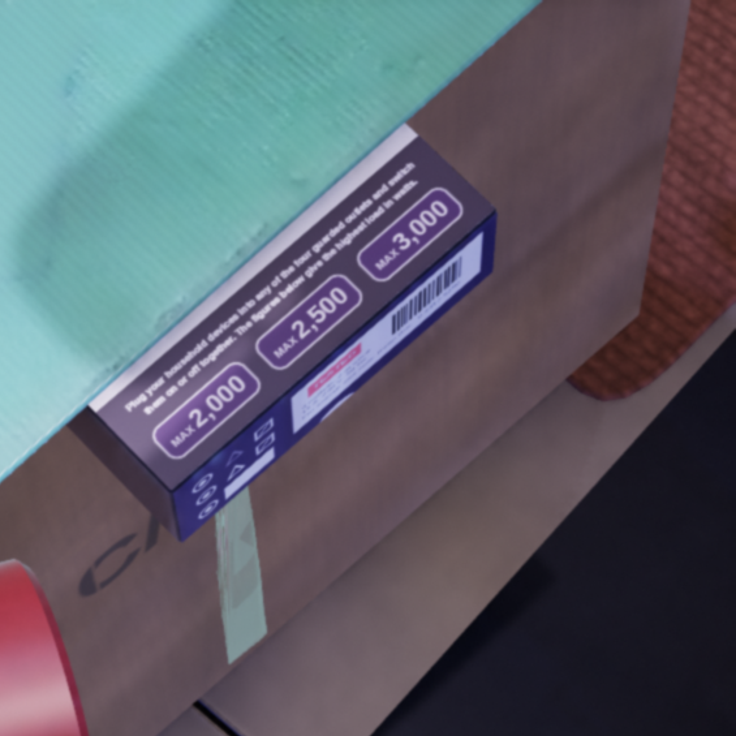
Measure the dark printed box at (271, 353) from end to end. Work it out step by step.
Actual size: about 14.2 cm
Opposite edges: (123, 485), (466, 181)
Size in the image = sqrt((466 - 123)^2 + (485 - 181)^2) = 458 px
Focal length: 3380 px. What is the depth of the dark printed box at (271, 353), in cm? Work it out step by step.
Distance from the camera = focal length * actual size / size in the image = 3380 * 14.2 / 458 = 104.8 cm
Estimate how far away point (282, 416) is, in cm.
103.7
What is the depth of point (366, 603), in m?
1.639
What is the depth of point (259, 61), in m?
1.063
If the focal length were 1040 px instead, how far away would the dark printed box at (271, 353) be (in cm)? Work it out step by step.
Distance from the camera = focal length * actual size / size in the image = 1040 * 14.2 / 458 = 32.2 cm
